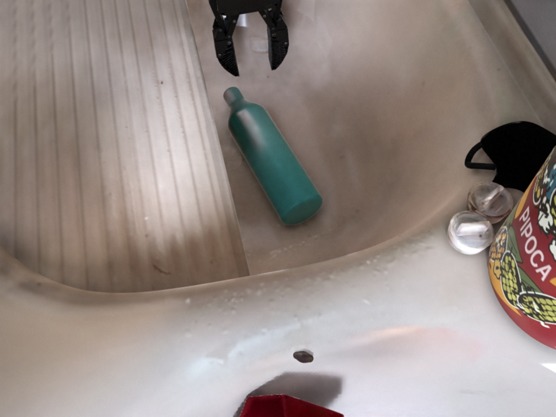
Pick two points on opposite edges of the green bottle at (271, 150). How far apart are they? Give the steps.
Real size ≈ 6.2 cm
Opposite edges: (249, 165), (286, 142)
Apparent size = √((286 - 249)² + (165 - 142)²) = 44 px
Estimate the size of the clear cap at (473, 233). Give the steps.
Real size ≈ 3.7 cm
Opposite edges: (449, 225), (492, 240)
Apparent size = √((492 - 449)² + (240 - 225)²) = 46 px
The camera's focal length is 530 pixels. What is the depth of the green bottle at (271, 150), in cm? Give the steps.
Distance = focal length · real size / apparent size = 530 · 6.2 / 44 = 74.7 cm
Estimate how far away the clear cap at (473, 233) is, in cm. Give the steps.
Distance = focal length · real size / apparent size = 530 · 3.7 / 46 = 42.6 cm
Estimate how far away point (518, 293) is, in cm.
39.2
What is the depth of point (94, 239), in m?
0.480
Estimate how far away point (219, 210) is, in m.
0.546
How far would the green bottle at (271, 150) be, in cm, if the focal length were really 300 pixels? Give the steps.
Distance = focal length · real size / apparent size = 300 · 6.2 / 44 = 42.3 cm
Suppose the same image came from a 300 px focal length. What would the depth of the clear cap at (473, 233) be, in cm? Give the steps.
Distance = focal length · real size / apparent size = 300 · 3.7 / 46 = 24.1 cm
